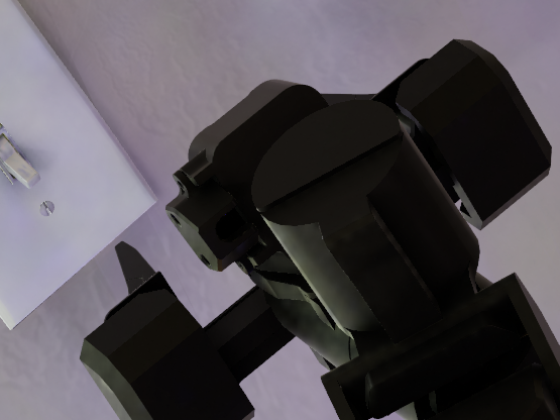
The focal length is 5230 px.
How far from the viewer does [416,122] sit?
1.896 meters

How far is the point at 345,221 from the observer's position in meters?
1.741

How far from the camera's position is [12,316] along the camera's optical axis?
2.092 meters

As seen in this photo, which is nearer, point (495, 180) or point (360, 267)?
point (360, 267)

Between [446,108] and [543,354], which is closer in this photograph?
[543,354]

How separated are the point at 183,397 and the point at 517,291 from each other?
0.167 meters

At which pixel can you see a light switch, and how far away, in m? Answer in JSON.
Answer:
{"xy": [3, 55], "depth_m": 2.057}

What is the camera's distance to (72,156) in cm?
208.6

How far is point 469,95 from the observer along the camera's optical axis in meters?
1.896

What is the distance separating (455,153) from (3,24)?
0.237 m

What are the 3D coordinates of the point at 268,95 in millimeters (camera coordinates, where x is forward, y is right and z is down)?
(1847, -4, -40)

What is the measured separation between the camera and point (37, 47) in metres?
2.063

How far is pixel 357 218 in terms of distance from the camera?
173.9cm

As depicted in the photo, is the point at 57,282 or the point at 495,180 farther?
the point at 57,282

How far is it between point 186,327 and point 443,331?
13.5 cm

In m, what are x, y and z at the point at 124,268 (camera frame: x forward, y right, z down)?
(1.942, -0.058, 0.022)

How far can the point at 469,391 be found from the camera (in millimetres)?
1801

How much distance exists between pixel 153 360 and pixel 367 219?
0.158 m
